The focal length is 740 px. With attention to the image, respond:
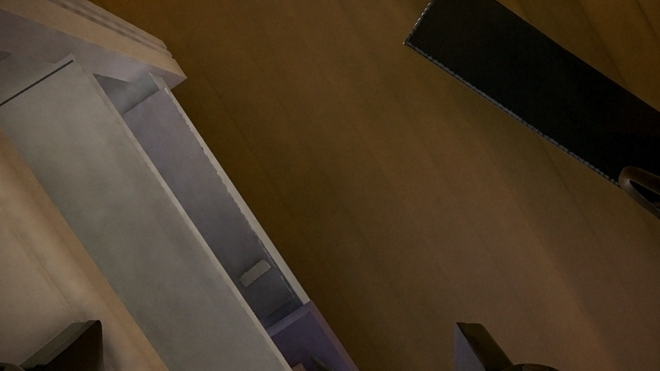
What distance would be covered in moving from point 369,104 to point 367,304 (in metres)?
0.22

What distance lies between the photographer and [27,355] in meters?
0.19

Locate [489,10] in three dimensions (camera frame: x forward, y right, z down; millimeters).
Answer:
(665, 143, -157)

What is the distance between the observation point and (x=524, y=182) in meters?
0.82

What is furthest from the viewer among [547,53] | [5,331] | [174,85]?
[174,85]

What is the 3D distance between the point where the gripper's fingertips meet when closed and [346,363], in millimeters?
463

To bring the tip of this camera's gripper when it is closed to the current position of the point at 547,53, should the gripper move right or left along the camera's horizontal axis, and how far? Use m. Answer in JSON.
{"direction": "right", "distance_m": 0.211}

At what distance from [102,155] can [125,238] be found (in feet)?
0.18

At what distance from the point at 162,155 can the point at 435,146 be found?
0.31 meters

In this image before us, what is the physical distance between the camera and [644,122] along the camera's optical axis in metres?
0.68

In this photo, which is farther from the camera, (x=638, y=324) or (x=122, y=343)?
(x=638, y=324)

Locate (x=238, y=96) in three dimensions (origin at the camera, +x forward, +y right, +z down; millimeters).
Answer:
(811, -100, -98)

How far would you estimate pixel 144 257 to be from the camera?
0.49 m

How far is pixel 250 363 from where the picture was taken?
0.49 metres

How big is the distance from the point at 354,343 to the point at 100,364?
0.67 metres

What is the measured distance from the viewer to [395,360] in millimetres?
833

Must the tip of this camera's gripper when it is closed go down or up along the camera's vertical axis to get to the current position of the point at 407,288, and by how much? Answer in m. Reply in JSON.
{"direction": "down", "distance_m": 0.074}

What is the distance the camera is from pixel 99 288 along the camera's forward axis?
0.645 feet

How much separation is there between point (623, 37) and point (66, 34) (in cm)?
60.5

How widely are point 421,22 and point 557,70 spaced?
13.3 centimetres

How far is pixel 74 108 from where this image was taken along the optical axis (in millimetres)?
480

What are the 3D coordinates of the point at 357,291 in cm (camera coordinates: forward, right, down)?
(82.7, 3.0, 11.9)

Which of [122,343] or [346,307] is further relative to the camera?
[346,307]

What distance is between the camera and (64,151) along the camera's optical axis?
0.48 meters

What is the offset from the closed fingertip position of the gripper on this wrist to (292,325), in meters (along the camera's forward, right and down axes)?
(0.442, -0.020, 0.078)

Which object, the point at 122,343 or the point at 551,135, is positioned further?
the point at 551,135

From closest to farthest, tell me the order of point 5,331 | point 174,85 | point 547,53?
point 5,331 → point 547,53 → point 174,85
